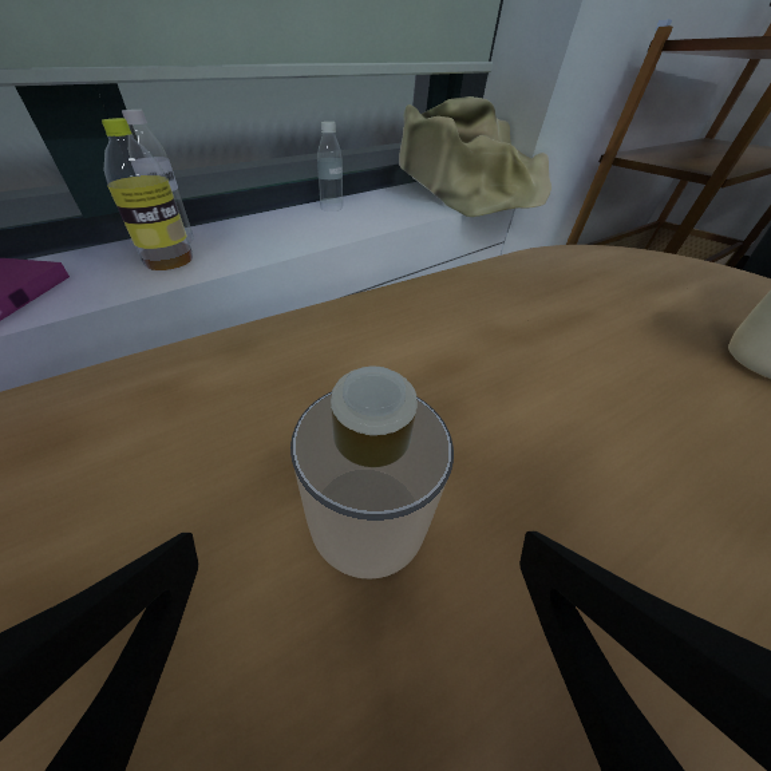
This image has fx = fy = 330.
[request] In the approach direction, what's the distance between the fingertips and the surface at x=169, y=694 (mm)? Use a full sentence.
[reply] The along-axis distance from the fingertips to the surface at x=169, y=694 works out to 8 millimetres.
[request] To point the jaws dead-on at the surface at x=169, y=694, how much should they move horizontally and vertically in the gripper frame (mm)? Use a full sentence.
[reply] Before approaching the surface at x=169, y=694, the arm must first move 78 millimetres to the left and 87 millimetres down.
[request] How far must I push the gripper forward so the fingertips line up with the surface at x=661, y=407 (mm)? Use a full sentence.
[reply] The approach depth from the fingertips to the surface at x=661, y=407 is about 155 millimetres.
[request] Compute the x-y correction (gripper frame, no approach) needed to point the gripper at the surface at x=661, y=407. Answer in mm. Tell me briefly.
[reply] You'd move 234 millimetres to the right and 17 millimetres down.
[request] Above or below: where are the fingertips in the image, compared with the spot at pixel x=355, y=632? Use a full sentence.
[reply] The fingertips appear above the spot at pixel x=355, y=632 in the image.
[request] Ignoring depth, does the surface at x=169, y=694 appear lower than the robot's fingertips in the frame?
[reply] Yes.
